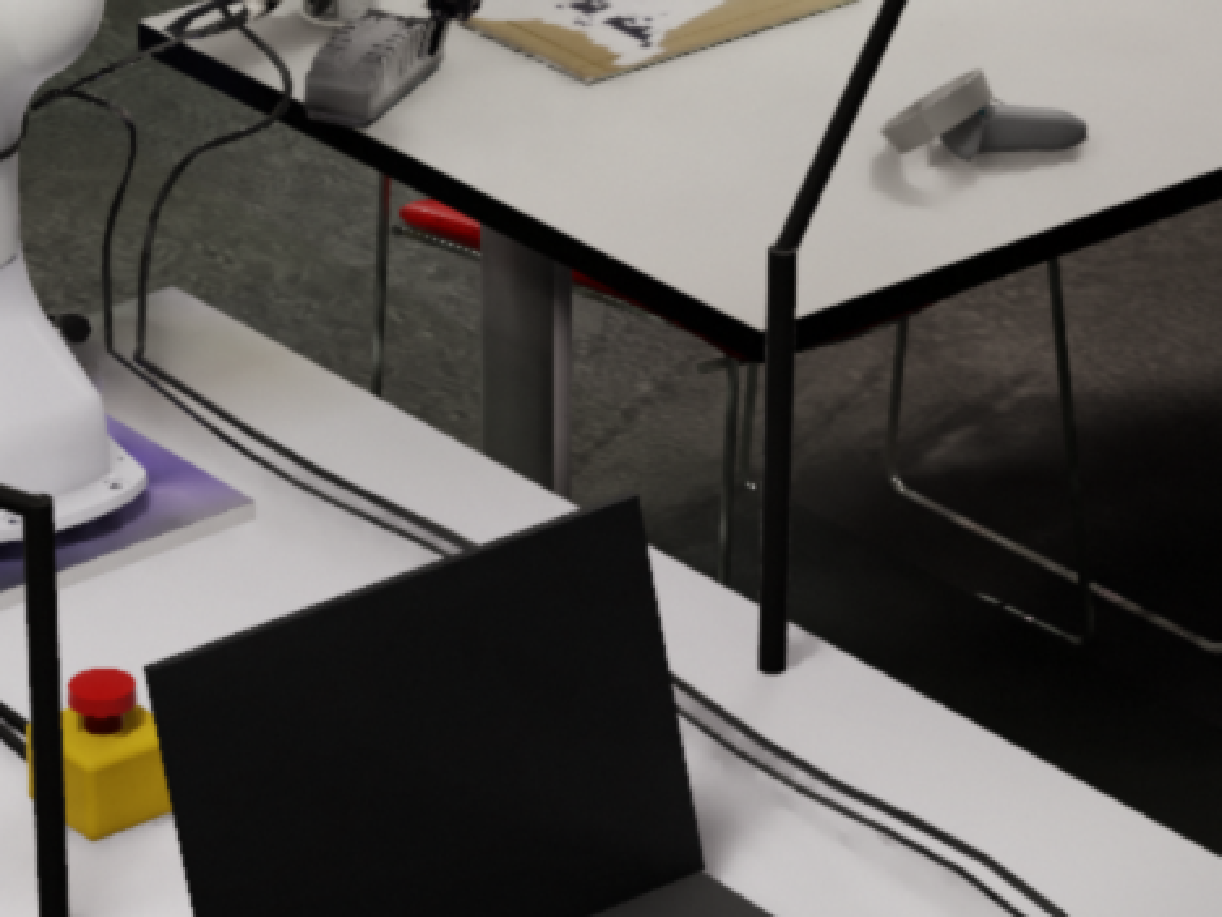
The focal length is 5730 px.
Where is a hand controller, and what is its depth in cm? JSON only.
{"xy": [967, 137], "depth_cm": 430.4}
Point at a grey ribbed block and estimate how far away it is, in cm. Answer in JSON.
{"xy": [377, 64], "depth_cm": 438.1}
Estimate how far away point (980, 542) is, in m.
5.353
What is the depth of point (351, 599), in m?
3.160
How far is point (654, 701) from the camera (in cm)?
328.8
